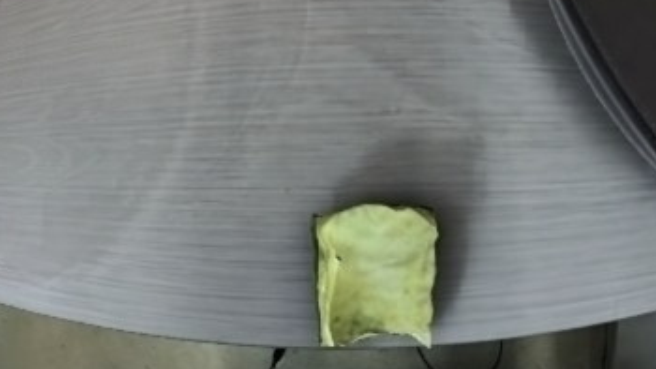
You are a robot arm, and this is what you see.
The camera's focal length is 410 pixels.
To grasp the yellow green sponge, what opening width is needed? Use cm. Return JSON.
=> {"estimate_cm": 5}
